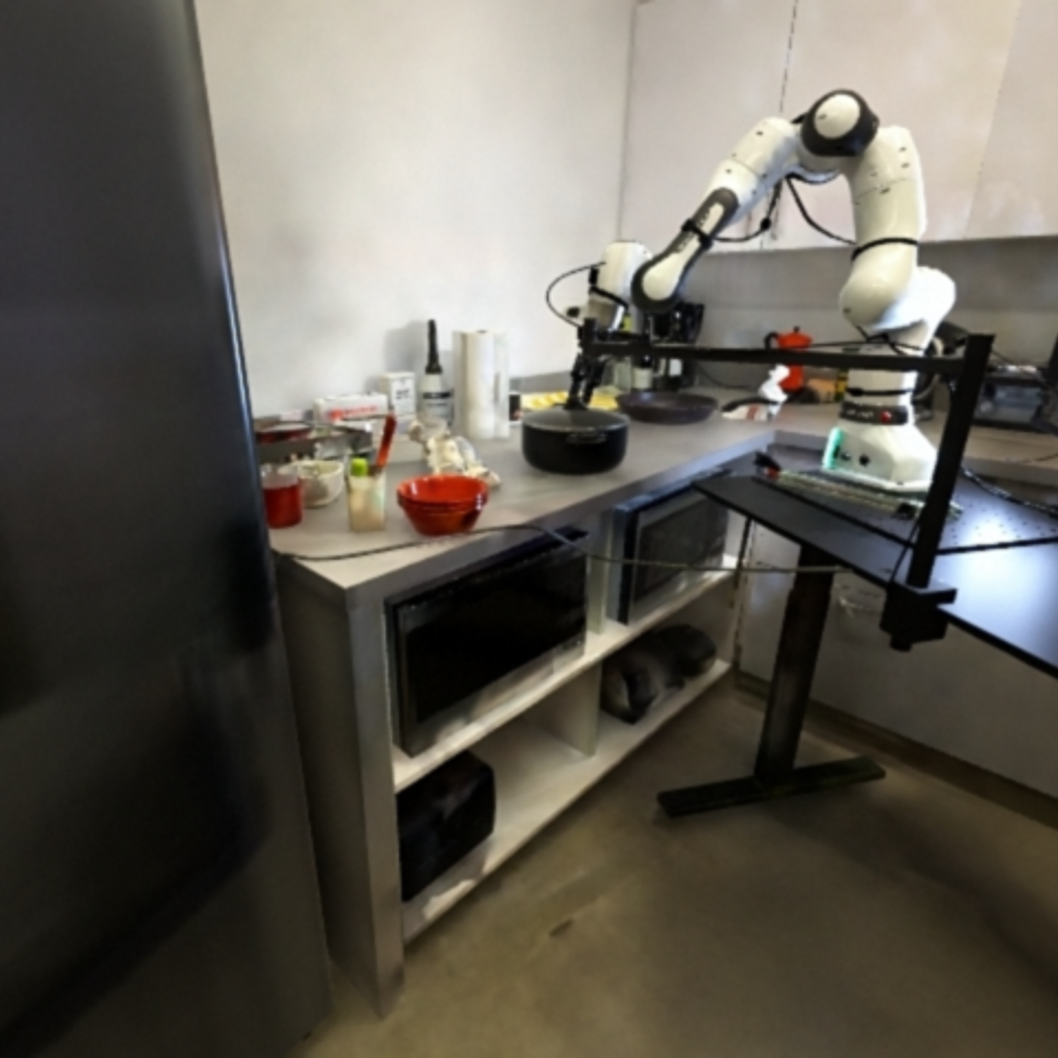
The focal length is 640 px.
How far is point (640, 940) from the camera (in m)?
1.382
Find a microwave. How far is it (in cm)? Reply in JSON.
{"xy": [470, 668], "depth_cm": 122.3}
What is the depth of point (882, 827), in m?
1.657
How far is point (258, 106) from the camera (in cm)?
142.5
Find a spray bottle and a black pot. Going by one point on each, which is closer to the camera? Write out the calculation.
Spray bottle: pixel (428, 395), depth ≈ 182.4 cm
Black pot: pixel (609, 446), depth ≈ 138.6 cm
Comparison: 138.6 < 182.4
Closer to the camera: black pot
